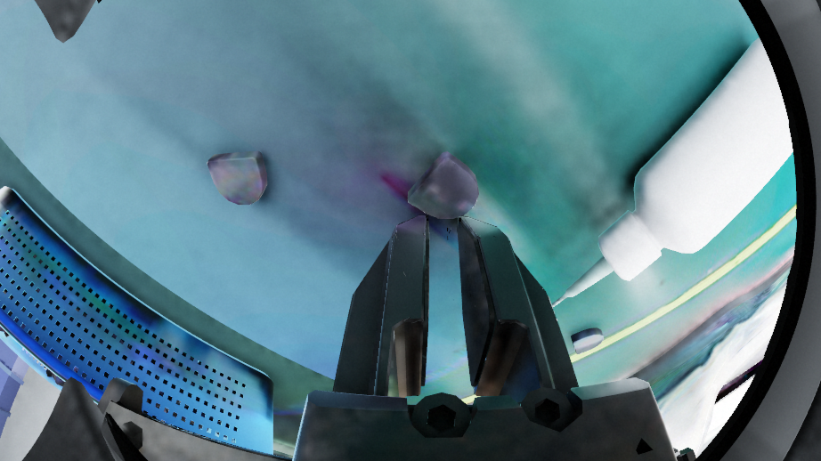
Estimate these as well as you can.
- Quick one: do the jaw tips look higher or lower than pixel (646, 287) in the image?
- higher
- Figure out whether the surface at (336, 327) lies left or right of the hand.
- left
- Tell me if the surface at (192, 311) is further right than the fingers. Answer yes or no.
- no
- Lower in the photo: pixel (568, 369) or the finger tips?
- pixel (568, 369)
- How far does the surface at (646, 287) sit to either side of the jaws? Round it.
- 10 centimetres right
